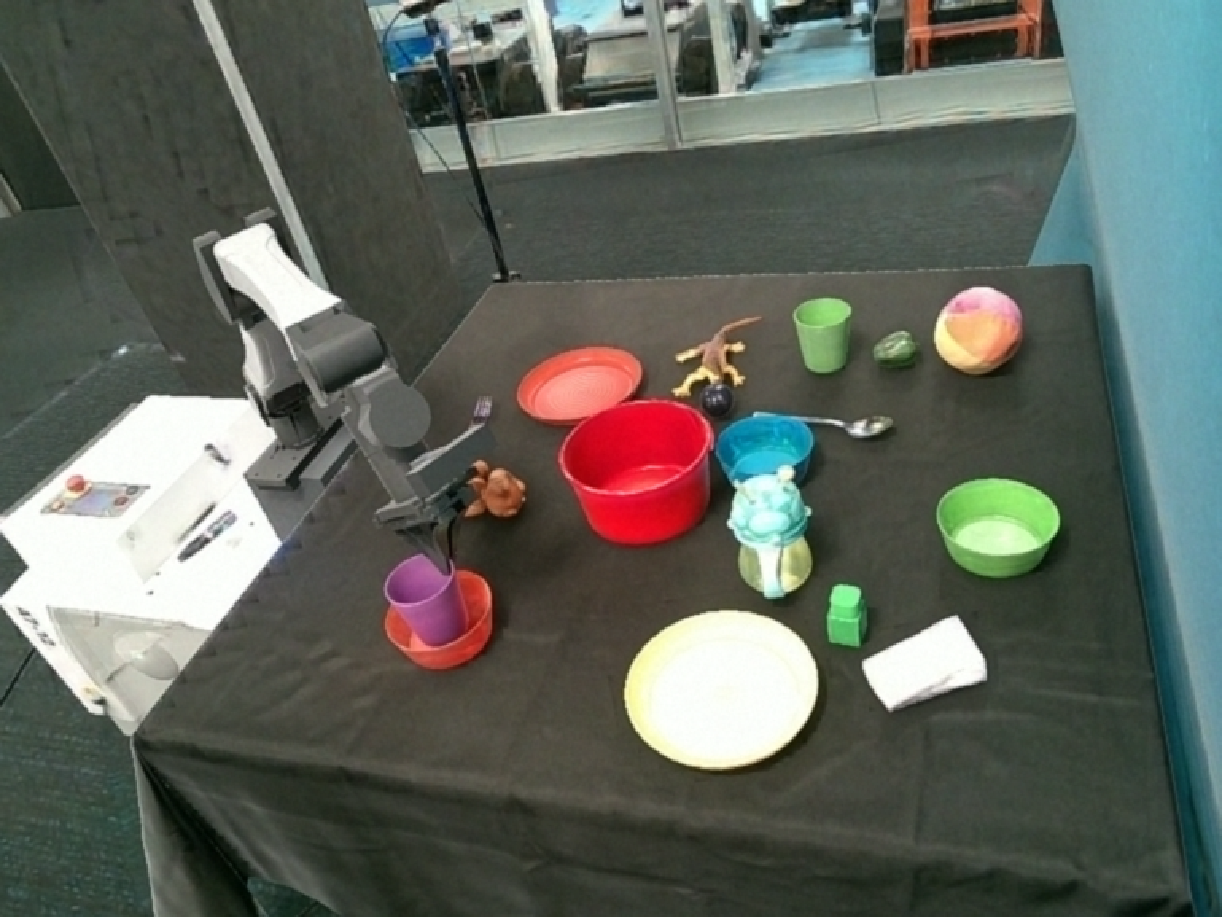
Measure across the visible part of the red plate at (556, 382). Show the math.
Real size ≈ 18.3 cm
Edge pixels: (523, 410), (636, 358)
Size in pixels = √((636 − 523)² + (410 − 358)²) = 124 px
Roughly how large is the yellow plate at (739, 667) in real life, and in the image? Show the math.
Real size ≈ 18.1 cm
Edge pixels: (625, 690), (817, 690)
Size in pixels = 817 − 625 = 192 px
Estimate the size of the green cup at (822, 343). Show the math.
Real size ≈ 10.1 cm
Edge pixels: (822, 299), (822, 372)
Size in pixels = 372 − 299 = 73 px
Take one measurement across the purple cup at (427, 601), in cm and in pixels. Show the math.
Real size ≈ 6.8 cm
Edge pixels: (404, 620), (457, 579)
Size in pixels = √((457 − 404)² + (620 − 579)²) = 67 px
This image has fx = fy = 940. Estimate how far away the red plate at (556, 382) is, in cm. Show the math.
Distance = focal length × real size / size in pixels = 940 × 18.3 / 124 = 138.7 cm
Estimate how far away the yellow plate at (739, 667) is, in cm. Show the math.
Distance = focal length × real size / size in pixels = 940 × 18.1 / 192 = 88.6 cm
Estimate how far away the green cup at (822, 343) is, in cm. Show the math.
Distance = focal length × real size / size in pixels = 940 × 10.1 / 73 = 130.1 cm
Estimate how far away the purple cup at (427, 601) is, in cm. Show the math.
Distance = focal length × real size / size in pixels = 940 × 6.8 / 67 = 95.4 cm
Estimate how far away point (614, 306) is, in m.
1.571
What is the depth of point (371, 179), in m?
2.483
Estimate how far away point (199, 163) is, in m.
2.199
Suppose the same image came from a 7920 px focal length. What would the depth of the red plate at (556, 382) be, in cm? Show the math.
Distance = focal length × real size / size in pixels = 7920 × 18.3 / 124 = 1168.8 cm
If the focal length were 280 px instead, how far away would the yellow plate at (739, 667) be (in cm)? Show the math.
Distance = focal length × real size / size in pixels = 280 × 18.1 / 192 = 26.4 cm
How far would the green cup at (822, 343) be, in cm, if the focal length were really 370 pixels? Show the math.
Distance = focal length × real size / size in pixels = 370 × 10.1 / 73 = 51.2 cm
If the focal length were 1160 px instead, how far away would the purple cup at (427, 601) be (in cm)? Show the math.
Distance = focal length × real size / size in pixels = 1160 × 6.8 / 67 = 117.7 cm
